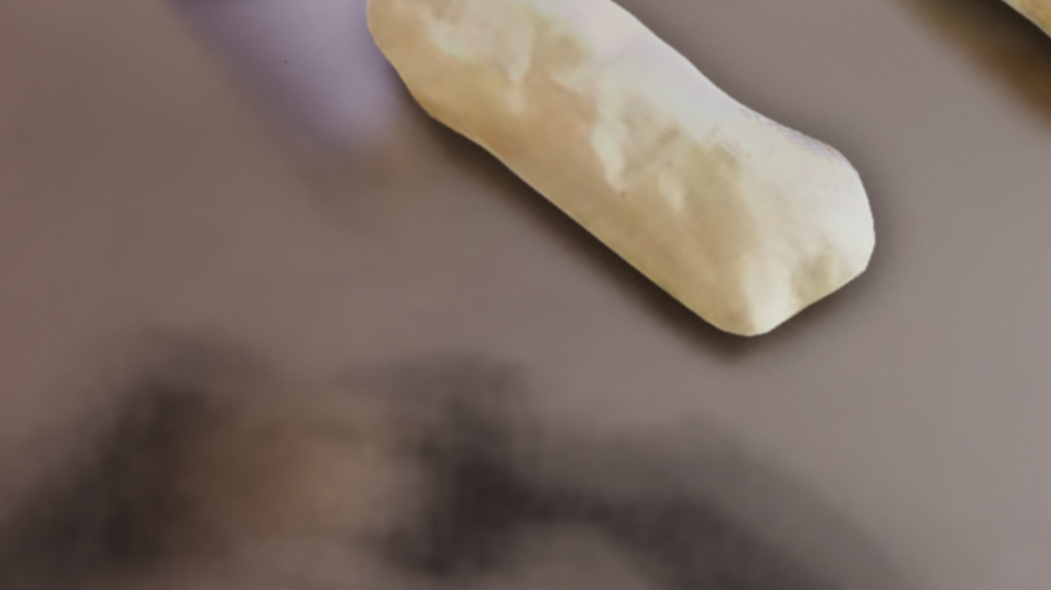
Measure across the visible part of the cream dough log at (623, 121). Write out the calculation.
True span ≈ 4.5 cm
Endpoints: (560, 208), (675, 50)
Span in the image = √((675 − 560)² + (208 − 50)²) = 195 px
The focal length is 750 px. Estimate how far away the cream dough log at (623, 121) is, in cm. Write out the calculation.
Depth = focal length × true span / span in the image = 750 × 4.5 / 195 = 17.3 cm
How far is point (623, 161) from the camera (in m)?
0.161
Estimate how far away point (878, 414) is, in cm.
16.2
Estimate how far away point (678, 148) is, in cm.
15.9
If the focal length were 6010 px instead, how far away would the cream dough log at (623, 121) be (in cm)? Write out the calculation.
Depth = focal length × true span / span in the image = 6010 × 4.5 / 195 = 138.7 cm
